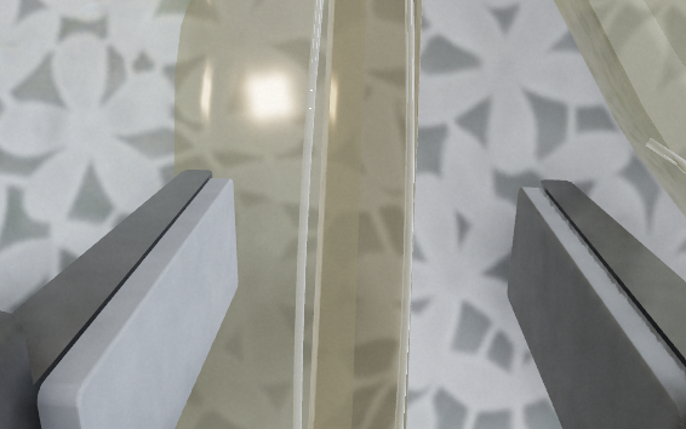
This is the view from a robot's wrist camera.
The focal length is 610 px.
* **the spot at pixel x=21, y=353 observed depth:** 4.0 centimeters
* **distance camera to the spot at pixel x=549, y=232:** 7.0 centimeters
* **depth to the spot at pixel x=606, y=229:** 6.9 centimeters
* **more distant of the spot at pixel x=203, y=253 / the spot at pixel x=19, y=406:** the spot at pixel x=203, y=253
